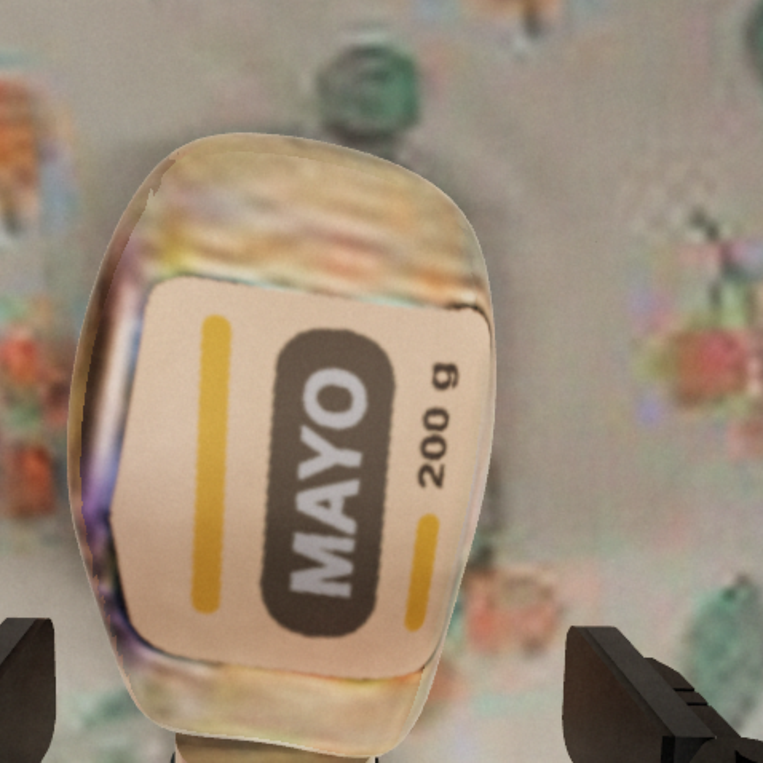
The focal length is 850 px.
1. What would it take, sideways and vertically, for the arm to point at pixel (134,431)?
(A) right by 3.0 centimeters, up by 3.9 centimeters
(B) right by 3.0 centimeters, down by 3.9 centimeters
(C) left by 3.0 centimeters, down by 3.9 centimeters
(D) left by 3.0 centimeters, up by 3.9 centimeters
(D) left by 3.0 centimeters, up by 3.9 centimeters
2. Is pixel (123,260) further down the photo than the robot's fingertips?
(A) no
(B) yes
(A) no
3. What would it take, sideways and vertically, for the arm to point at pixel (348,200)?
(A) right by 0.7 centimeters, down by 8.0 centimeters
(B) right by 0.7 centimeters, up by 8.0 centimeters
(B) right by 0.7 centimeters, up by 8.0 centimeters
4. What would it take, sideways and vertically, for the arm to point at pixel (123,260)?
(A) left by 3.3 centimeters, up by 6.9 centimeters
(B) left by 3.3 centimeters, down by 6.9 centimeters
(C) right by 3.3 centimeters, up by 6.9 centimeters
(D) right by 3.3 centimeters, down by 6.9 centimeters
(A) left by 3.3 centimeters, up by 6.9 centimeters
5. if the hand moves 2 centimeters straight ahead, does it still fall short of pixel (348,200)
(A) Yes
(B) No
(B) No
